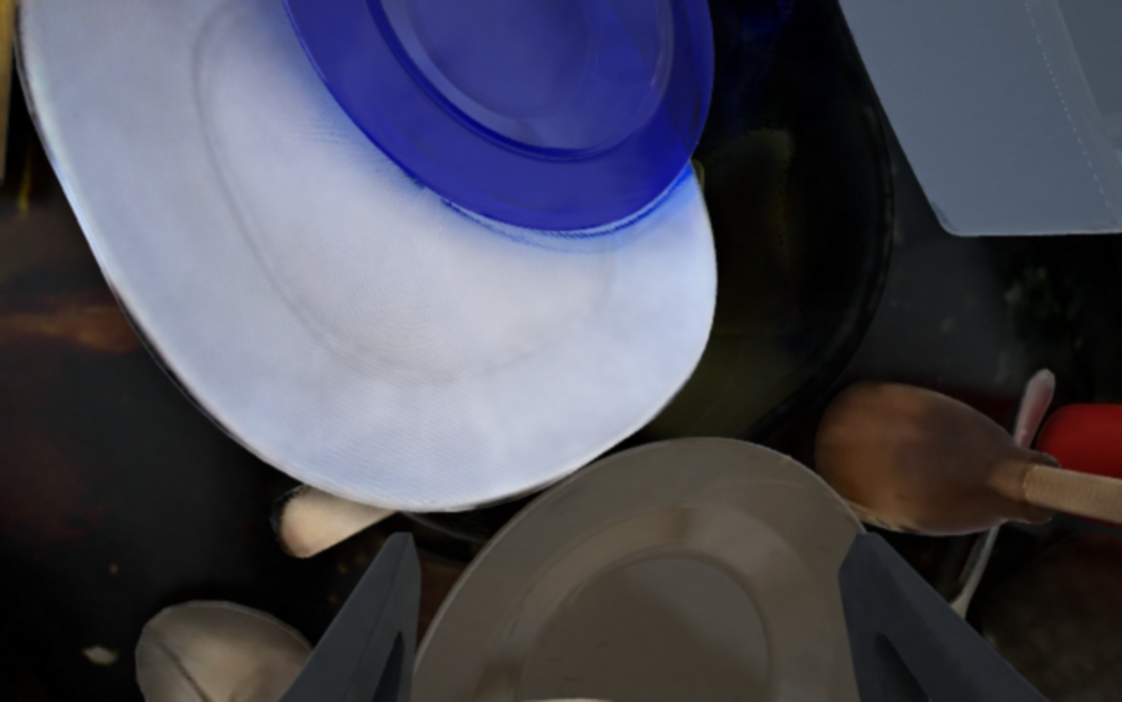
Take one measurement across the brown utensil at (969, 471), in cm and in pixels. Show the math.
True span ≈ 4.7 cm
Edge pixels: (954, 534), (984, 415)
Span in the image = √((984 − 954)² + (534 − 415)²) = 123 px
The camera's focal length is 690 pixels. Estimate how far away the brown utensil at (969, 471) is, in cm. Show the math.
Distance = focal length × true span ÷ span in the image = 690 × 4.7 ÷ 123 = 26.4 cm
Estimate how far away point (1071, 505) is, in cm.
22.1
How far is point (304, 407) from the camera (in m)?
0.21
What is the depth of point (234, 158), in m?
0.23
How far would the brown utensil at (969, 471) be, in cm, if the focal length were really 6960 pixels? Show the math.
Distance = focal length × true span ÷ span in the image = 6960 × 4.7 ÷ 123 = 266.0 cm
